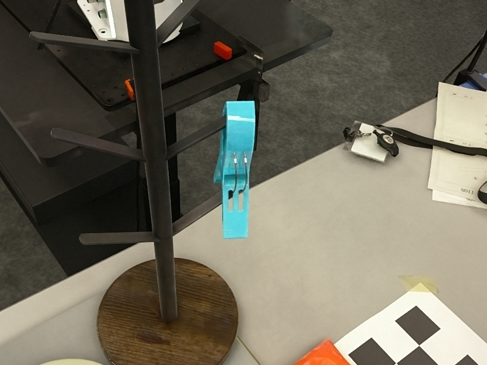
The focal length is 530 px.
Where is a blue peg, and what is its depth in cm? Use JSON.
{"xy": [243, 122], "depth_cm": 41.1}
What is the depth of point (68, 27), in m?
0.990
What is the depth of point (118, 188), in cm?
167.5
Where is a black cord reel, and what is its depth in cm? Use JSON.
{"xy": [384, 139], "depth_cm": 84.9}
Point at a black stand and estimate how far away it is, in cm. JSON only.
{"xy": [153, 332], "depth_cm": 61.9}
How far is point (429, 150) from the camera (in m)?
0.877
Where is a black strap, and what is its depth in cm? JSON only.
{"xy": [425, 142], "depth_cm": 87.5}
